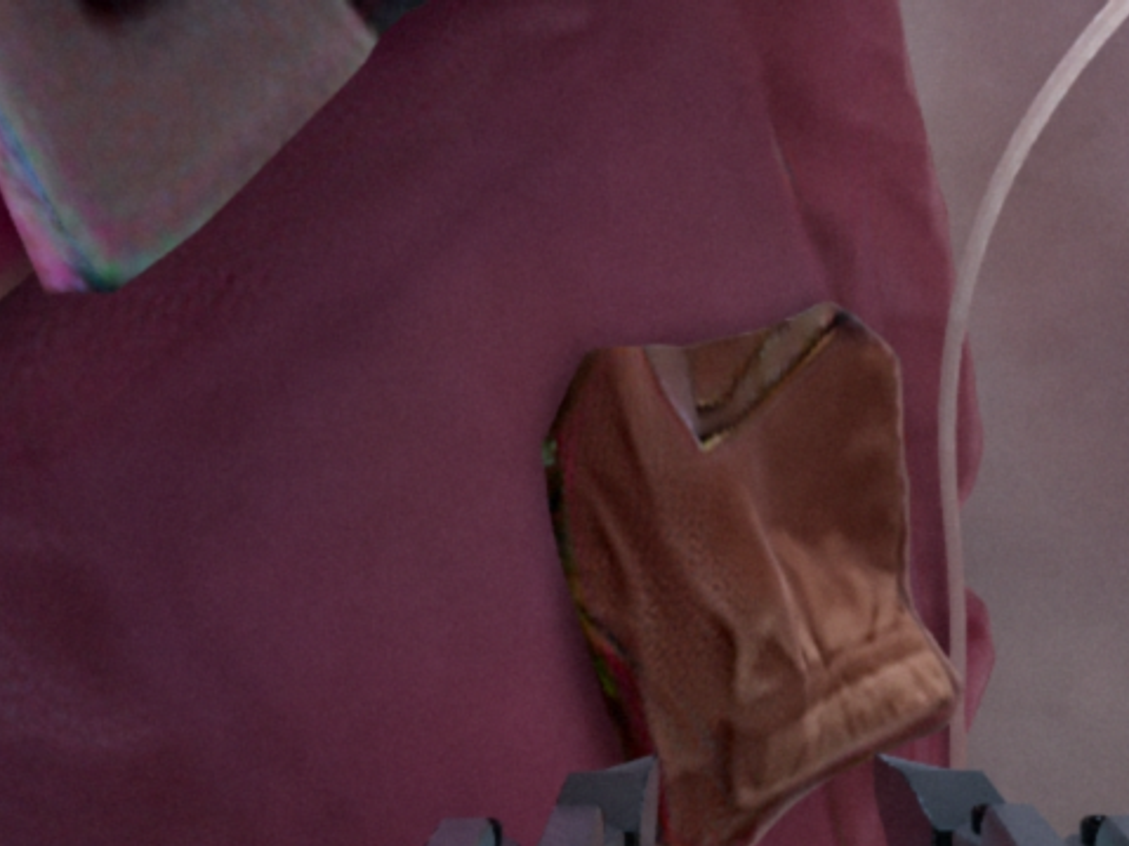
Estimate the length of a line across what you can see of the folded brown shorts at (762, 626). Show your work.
Actual size ~ 12.0 cm
Opposite edges: (704, 339), (798, 800)
Size in the image = sqrt((798 - 704)**2 + (800 - 339)**2) = 470 px
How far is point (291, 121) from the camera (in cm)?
13.5
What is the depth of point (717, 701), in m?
0.29
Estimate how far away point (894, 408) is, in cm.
40.0
